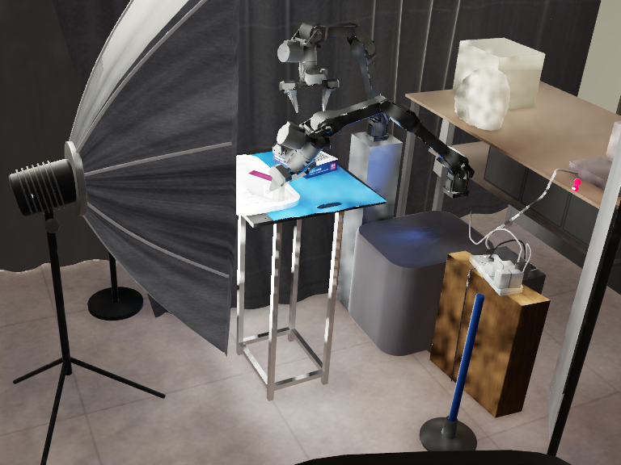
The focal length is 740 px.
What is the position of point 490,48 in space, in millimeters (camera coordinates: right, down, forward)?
(748, -768, 3071)

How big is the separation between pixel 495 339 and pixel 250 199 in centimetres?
95.0

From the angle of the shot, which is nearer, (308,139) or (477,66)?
(308,139)

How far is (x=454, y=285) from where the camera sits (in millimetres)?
2590

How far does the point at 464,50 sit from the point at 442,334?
123.9 cm

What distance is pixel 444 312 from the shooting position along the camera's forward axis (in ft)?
8.77

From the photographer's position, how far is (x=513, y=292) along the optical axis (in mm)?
2378

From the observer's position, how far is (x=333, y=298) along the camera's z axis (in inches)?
97.39

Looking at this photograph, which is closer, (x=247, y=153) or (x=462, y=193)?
(x=462, y=193)

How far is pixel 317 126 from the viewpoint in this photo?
205.0 cm

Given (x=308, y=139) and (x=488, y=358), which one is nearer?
(x=308, y=139)

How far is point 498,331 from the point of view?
2442 mm

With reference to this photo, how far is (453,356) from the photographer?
2680 mm

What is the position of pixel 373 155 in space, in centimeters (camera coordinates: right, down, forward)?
(22.9, -28.3, 270.4)

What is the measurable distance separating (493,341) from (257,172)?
97.4 centimetres

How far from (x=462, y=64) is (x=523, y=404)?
4.767 ft

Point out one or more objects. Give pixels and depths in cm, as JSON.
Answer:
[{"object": "mottled bag", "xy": [483, 111], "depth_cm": 283.1}, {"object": "power strip", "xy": [504, 281], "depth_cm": 234.3}, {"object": "blue cloth", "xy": [328, 188], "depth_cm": 233.6}]

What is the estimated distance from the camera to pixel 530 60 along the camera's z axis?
9.921ft
